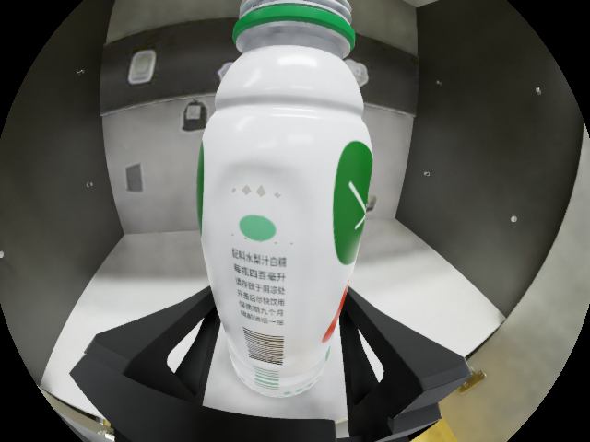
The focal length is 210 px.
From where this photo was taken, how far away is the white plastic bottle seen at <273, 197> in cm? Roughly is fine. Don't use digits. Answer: five centimetres
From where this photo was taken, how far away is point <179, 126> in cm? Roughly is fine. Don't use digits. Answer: twenty-four centimetres
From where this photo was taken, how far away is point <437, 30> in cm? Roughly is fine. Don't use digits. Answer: nineteen centimetres
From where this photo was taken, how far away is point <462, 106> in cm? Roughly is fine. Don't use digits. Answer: twenty centimetres
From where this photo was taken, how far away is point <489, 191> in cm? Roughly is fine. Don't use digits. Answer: nineteen centimetres
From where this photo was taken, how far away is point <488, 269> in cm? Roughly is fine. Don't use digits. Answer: nineteen centimetres
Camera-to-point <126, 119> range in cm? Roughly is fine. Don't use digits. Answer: twenty-one centimetres
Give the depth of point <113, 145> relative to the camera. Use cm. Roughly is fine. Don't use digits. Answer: twenty-two centimetres
